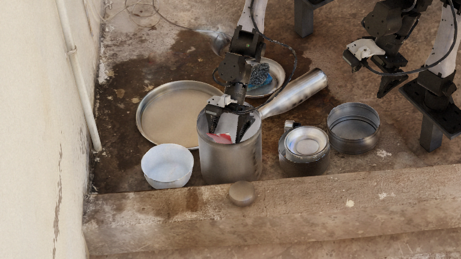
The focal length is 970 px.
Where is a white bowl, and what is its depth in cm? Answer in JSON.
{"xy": [165, 158], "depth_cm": 268.9}
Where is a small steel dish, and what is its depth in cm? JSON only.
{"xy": [315, 142], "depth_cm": 262.8}
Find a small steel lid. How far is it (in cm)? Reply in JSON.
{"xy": [242, 195], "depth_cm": 245.4}
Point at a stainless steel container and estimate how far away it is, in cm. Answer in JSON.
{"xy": [352, 138], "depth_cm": 270.5}
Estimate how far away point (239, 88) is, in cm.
249.6
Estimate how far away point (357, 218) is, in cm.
246.0
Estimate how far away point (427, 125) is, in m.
2.577
